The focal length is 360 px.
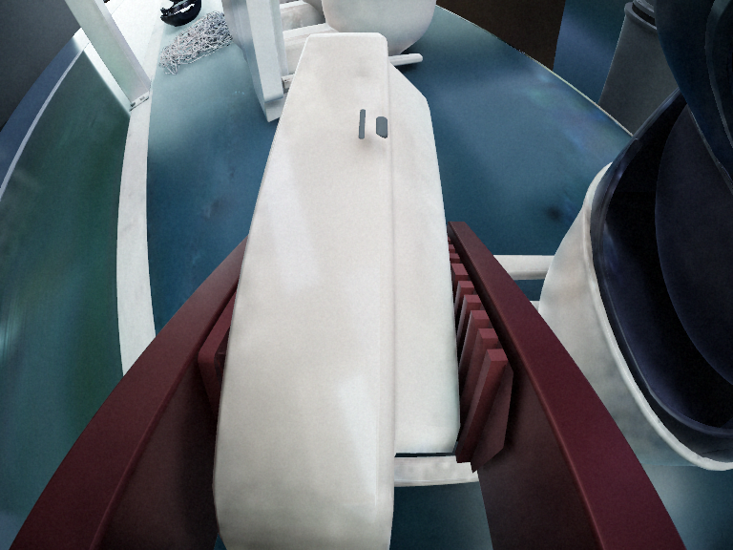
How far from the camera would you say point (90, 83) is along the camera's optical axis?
2.061 ft

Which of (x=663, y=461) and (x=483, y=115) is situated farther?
(x=483, y=115)

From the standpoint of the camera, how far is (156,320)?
0.243 m

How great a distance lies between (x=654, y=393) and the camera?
2.59 inches

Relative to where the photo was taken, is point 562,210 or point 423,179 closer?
point 423,179

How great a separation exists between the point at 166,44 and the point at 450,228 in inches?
32.16

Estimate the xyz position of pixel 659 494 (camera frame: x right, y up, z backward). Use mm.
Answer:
(167, -124, -129)

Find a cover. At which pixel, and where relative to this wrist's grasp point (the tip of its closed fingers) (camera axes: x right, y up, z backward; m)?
(196,5), offset (-0.379, 0.599, -0.503)

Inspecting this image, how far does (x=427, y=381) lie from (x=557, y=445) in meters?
0.019

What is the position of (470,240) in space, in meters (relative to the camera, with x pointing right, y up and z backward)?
(0.019, 0.006, -0.064)

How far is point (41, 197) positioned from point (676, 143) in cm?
70.4

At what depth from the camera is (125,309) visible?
0.254 meters

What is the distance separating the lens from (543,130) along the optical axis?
0.856 ft

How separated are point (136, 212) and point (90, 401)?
188mm

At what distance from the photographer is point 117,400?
0.088 feet

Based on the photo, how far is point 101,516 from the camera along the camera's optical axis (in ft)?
0.055

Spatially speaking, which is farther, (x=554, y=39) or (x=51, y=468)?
(x=554, y=39)

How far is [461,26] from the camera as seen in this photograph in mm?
366
